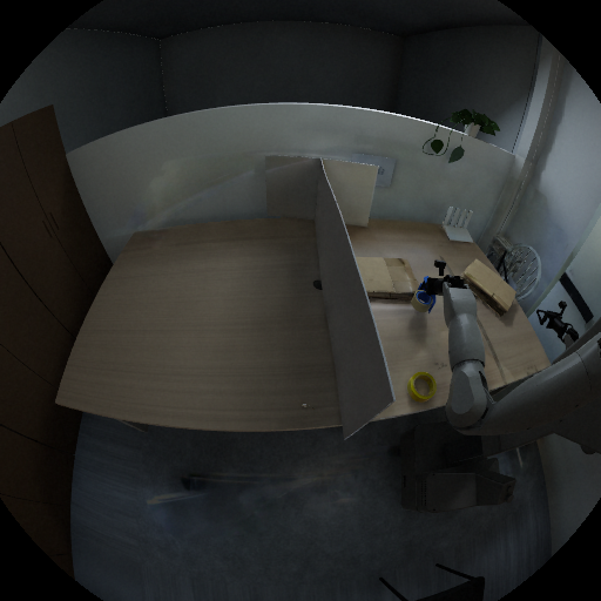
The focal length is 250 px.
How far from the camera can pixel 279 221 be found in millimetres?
1437

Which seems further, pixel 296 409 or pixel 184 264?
pixel 184 264

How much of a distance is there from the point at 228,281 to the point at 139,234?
87.1 cm

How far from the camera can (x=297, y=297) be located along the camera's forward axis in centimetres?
104.5

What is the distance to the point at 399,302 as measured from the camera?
104.5 centimetres

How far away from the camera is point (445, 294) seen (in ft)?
2.329

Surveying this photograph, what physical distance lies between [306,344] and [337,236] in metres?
0.399

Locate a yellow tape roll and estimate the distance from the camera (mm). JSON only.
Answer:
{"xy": [424, 375], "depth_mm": 783}

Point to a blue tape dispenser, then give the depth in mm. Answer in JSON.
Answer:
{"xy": [416, 303], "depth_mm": 928}

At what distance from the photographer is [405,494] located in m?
0.957

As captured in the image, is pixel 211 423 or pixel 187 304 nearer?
pixel 211 423

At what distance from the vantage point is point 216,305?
1.002 metres

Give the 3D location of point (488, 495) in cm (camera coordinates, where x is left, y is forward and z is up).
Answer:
(-77.7, 57.6, -80.6)

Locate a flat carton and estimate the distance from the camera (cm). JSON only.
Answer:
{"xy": [481, 276], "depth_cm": 111.5}

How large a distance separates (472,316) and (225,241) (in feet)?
3.956

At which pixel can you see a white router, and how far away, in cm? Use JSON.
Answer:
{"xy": [461, 236], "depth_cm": 142.0}

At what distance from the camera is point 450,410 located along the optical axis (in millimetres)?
454

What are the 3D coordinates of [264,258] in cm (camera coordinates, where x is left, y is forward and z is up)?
(17.7, 120.4, 20.6)

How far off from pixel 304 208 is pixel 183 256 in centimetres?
74.5

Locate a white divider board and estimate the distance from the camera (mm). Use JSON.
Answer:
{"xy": [309, 198], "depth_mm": 1349}

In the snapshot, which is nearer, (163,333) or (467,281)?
(163,333)

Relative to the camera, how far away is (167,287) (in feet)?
3.494
